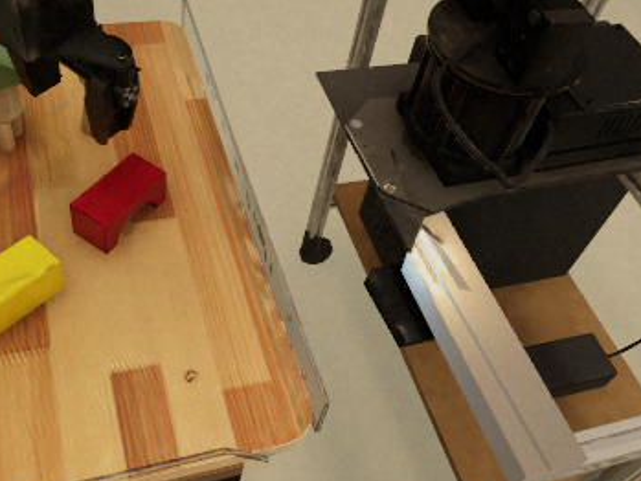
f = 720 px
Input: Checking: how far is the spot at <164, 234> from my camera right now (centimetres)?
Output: 47.2 cm
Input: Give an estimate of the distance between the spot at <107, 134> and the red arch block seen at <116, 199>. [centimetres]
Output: 5.6 cm
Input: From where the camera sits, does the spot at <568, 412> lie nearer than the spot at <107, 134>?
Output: No
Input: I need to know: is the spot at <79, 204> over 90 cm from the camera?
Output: No
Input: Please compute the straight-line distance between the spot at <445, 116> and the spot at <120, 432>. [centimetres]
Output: 25.6 cm
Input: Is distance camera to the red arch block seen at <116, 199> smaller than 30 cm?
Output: No
